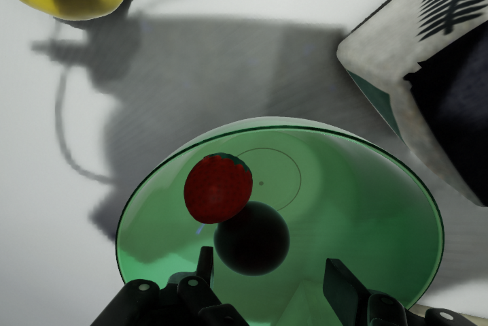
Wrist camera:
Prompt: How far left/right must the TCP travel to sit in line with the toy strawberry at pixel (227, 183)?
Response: 0.9 inches left or so.

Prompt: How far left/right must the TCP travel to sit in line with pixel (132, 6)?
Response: 3.1 inches left or so.

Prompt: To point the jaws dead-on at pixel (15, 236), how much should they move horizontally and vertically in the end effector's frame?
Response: Move the gripper 8.7 inches left and 0.8 inches down.

